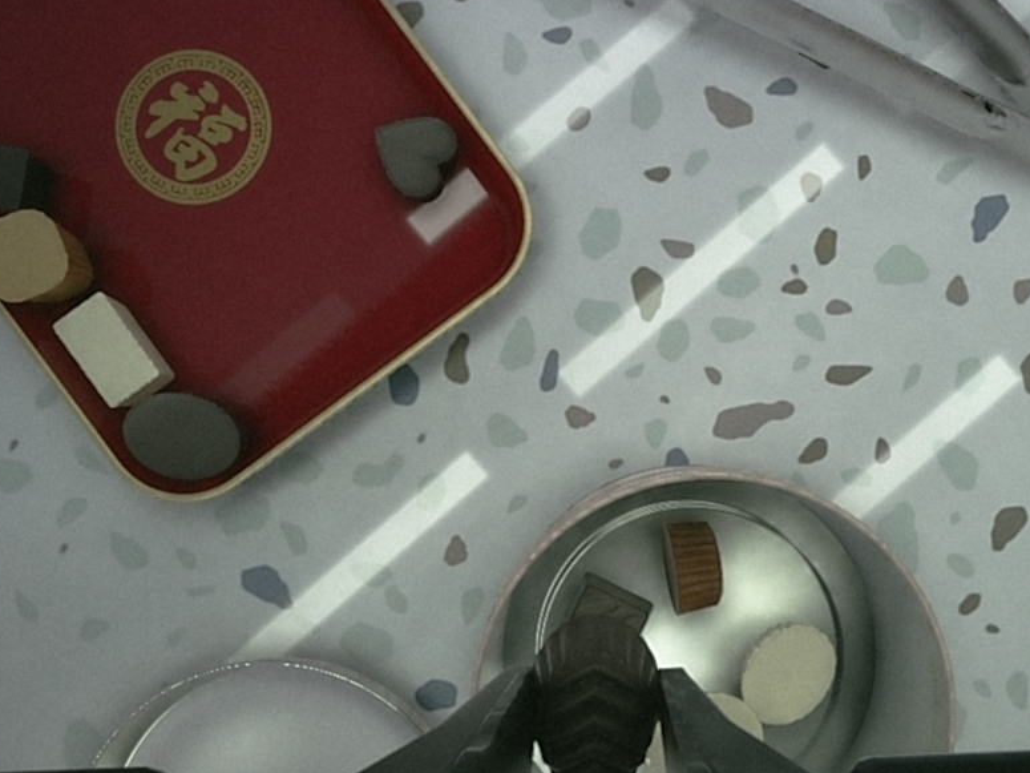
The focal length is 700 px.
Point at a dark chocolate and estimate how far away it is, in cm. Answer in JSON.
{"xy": [177, 453], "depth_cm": 23.8}
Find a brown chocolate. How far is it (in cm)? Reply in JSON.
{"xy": [683, 551], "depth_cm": 22.8}
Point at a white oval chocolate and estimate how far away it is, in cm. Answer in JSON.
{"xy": [804, 671], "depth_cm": 23.2}
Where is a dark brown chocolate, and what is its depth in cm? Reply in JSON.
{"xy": [590, 685], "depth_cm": 13.3}
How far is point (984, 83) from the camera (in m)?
0.26
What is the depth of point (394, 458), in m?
0.26
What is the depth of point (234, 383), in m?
0.25
